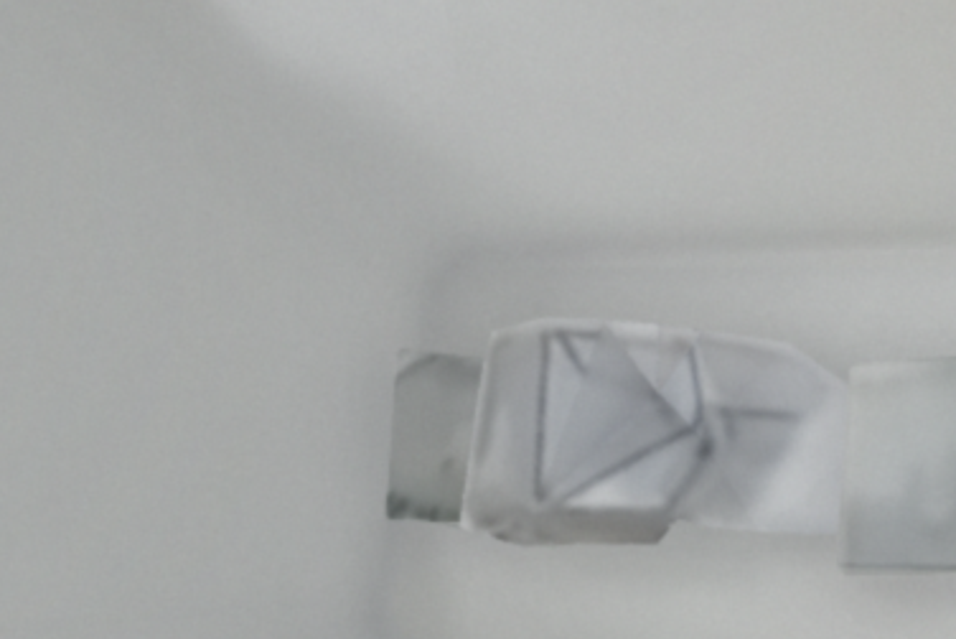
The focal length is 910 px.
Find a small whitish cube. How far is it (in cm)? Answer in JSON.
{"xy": [911, 431], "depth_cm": 9.2}
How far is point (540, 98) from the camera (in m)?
0.098
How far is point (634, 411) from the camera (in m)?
0.109
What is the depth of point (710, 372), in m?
0.106
